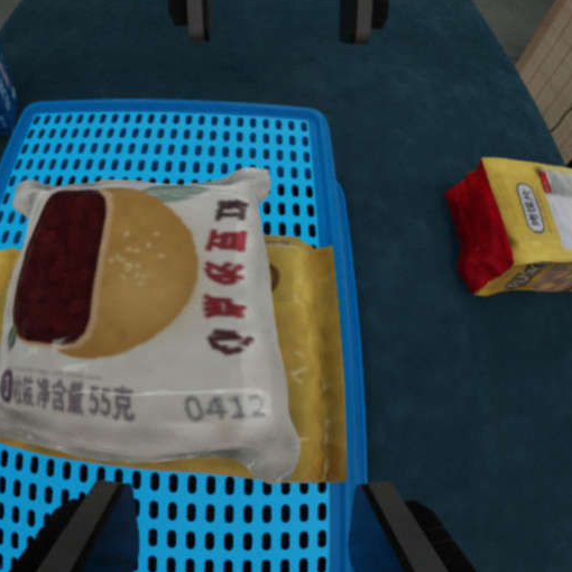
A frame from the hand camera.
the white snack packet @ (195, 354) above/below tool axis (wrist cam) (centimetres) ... up by 3
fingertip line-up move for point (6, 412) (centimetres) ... left by 7 and up by 1
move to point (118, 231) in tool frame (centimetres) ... left by 4, up by 6 and forward by 4
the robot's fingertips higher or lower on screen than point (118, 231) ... lower
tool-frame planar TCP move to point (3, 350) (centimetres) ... left by 7 and up by 3
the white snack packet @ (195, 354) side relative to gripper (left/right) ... left
